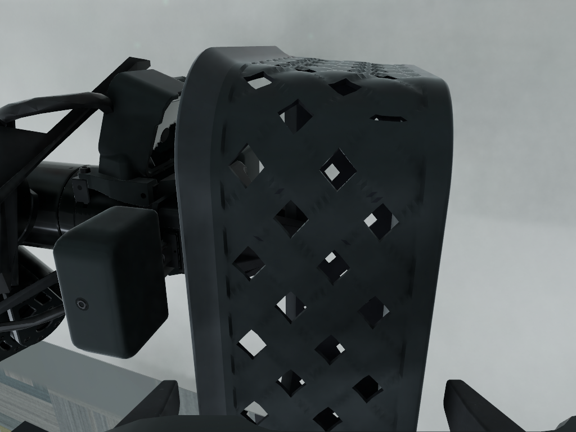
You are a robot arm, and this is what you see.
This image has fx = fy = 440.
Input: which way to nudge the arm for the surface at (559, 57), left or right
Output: right
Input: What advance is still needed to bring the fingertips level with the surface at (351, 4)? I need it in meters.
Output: 0.230 meters
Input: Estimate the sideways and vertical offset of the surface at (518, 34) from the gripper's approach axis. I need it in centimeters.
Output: right by 13.4 centimeters, up by 10.6 centimeters
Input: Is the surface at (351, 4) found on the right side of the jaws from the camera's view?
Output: yes
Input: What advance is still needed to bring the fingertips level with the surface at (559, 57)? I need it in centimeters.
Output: 17.5 centimeters
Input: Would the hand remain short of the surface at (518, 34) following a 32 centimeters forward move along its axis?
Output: no
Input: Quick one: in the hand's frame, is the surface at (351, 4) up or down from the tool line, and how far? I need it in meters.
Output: up by 0.126 meters
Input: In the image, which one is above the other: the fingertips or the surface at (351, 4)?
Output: the surface at (351, 4)
